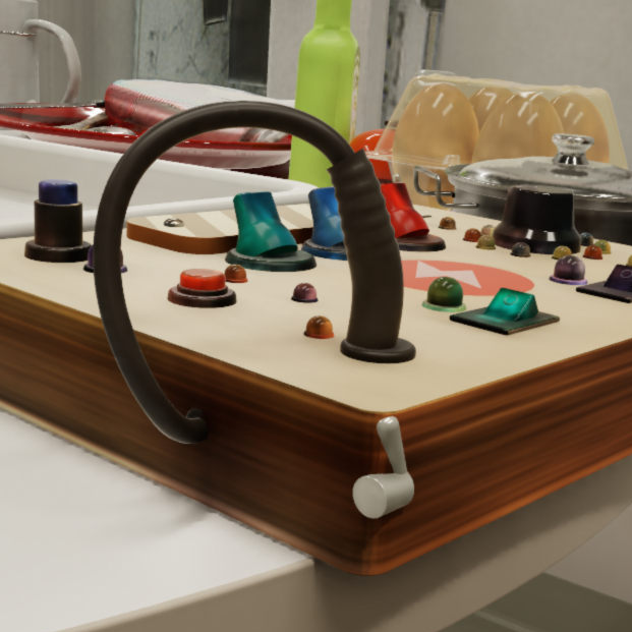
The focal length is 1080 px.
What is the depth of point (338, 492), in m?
0.175
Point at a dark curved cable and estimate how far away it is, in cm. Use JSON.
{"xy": [372, 226], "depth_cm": 18.8}
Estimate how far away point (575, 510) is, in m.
0.250
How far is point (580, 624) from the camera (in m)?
1.568
